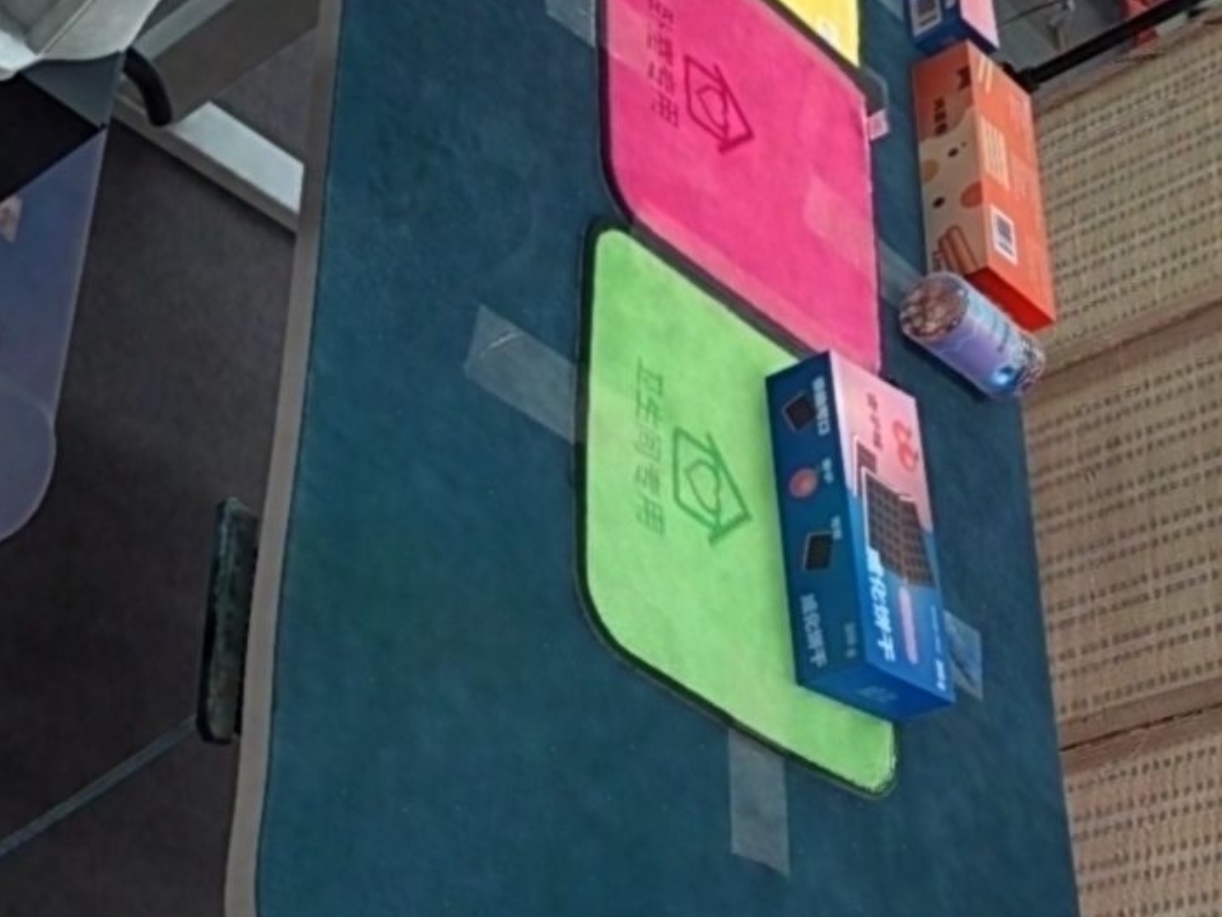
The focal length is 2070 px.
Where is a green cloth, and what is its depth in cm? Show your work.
Location: (665, 358)
Endpoints: (582, 258), (850, 791)
Span in the image = sqrt((850 - 582)**2 + (791 - 258)**2) = 597 px
True span ~ 35.3 cm
Distance from the camera = focal length * true span / span in the image = 2070 * 35.3 / 597 = 122.4 cm
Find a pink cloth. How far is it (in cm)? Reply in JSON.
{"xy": [771, 133], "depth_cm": 143.2}
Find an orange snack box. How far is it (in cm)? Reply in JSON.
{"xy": [1003, 208], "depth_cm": 155.5}
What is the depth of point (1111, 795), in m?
1.919
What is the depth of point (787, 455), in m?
1.282
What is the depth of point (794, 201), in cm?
142.2
